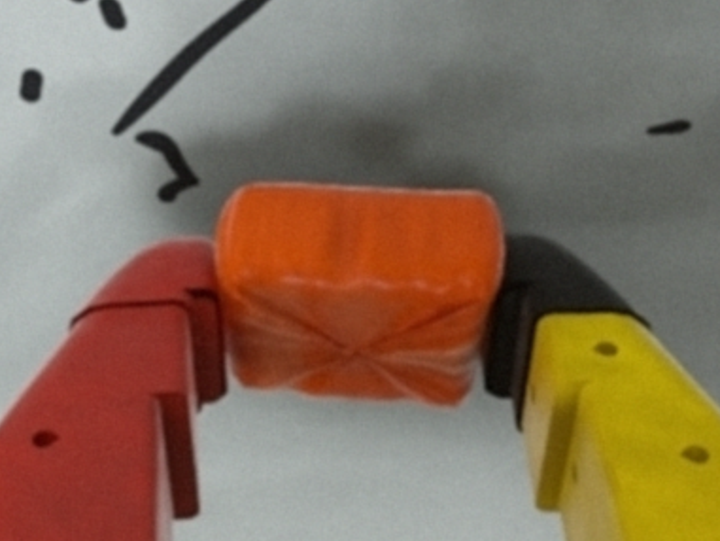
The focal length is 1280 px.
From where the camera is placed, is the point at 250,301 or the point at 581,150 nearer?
the point at 250,301

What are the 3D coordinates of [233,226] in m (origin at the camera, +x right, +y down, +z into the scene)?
(-0.009, -0.003, 0.091)

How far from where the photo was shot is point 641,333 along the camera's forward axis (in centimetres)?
8.9

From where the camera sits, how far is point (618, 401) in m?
0.084

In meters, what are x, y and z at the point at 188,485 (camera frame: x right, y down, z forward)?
(-0.012, 0.015, 0.090)

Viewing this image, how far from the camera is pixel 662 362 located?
87 millimetres

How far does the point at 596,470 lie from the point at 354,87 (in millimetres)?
39

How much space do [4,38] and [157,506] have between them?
0.144 ft

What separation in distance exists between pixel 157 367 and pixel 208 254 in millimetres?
13

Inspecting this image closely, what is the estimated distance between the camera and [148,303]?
10.2 cm

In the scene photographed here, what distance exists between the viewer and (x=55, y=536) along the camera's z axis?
0.074 metres

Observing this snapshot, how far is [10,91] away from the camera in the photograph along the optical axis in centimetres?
10.6

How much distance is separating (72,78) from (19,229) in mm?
24

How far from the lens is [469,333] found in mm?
95

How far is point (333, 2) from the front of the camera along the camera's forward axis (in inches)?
3.84

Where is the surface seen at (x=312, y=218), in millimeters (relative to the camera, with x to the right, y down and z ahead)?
(-3, -4, 91)

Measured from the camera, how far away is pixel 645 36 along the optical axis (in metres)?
0.100

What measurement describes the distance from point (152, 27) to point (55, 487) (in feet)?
0.130
